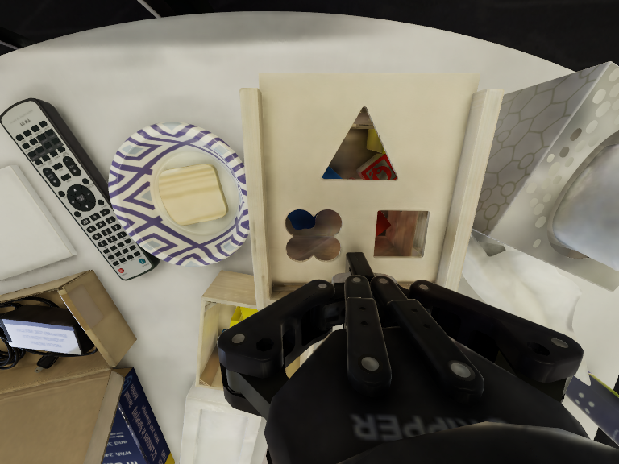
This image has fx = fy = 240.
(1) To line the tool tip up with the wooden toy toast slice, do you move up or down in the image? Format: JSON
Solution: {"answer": "up"}
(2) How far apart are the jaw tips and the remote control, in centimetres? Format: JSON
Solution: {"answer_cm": 30.7}
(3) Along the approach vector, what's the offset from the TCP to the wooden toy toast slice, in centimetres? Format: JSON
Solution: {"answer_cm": 11.9}
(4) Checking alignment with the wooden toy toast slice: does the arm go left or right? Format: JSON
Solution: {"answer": "left"}
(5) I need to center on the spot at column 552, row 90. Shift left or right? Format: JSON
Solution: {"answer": "right"}
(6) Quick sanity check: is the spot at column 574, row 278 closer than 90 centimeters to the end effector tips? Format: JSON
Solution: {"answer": true}
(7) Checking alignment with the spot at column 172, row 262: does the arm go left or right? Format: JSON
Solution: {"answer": "left"}
